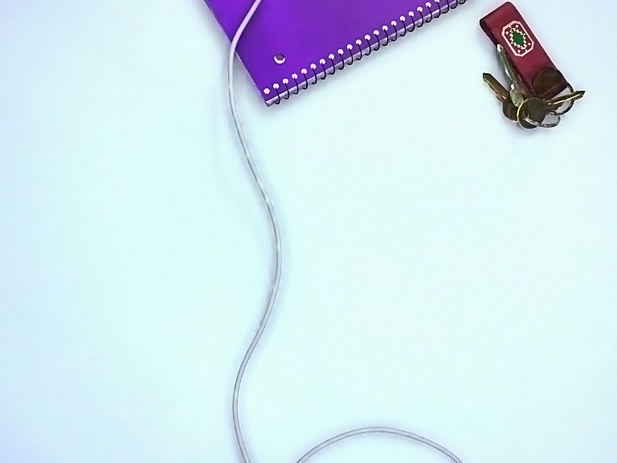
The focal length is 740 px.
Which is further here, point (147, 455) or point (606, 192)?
point (606, 192)

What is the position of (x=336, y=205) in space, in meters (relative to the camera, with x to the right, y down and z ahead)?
(0.021, -0.020, 0.555)

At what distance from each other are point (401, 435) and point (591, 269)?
7.71 inches

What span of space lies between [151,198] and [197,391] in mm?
143

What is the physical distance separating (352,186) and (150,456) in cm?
24.4

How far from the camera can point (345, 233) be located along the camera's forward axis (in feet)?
1.819

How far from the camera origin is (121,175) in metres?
0.539

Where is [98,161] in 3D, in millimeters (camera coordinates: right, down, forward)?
(-153, -51, 538)

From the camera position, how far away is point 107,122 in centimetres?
54.2

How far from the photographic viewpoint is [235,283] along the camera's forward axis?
54.2 cm

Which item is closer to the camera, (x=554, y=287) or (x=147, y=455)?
(x=147, y=455)

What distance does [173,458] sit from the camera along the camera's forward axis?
20.70 inches

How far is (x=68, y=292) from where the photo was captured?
1.732ft

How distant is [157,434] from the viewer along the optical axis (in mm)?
526

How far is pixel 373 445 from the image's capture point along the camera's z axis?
543 mm

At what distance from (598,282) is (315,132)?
24.8cm
